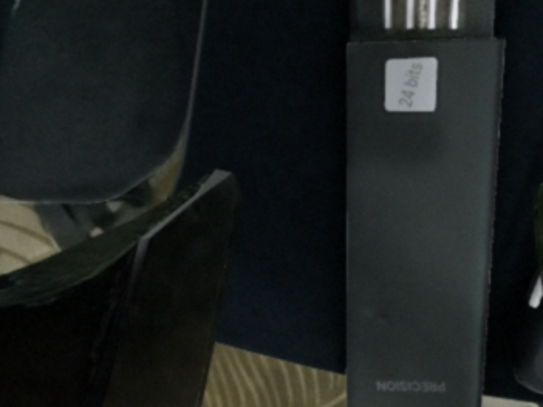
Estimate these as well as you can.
**The dark grey screwdriver case @ column 433, row 101 is how far from the camera?**
About 208 millimetres.

**which of the point at column 104, row 300 and the point at column 62, row 198 does the camera see from farther away**
The point at column 62, row 198.

**Please report the distance between the lens and the point at column 85, row 85.**
About 395 millimetres.

**Quick one: the point at column 187, row 82 nearer the lens than the point at column 531, row 288?**
No.

**Do you think the point at column 70, row 161 or the point at column 529, row 118 is closer to the camera?**
The point at column 529, row 118.

